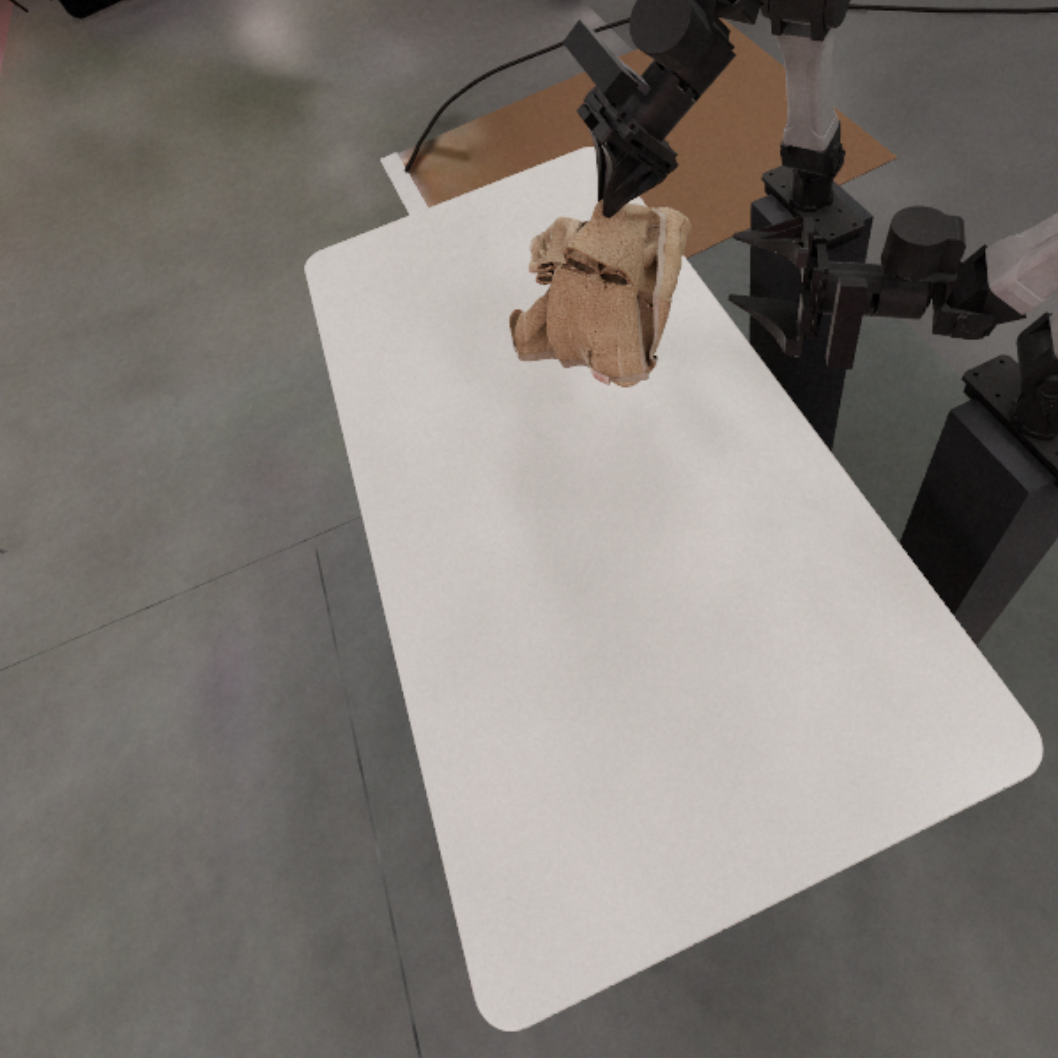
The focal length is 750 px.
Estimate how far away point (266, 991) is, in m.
1.41
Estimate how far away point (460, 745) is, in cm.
82.4
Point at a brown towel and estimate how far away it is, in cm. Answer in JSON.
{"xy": [620, 262], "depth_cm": 81.4}
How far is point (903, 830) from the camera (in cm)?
71.0
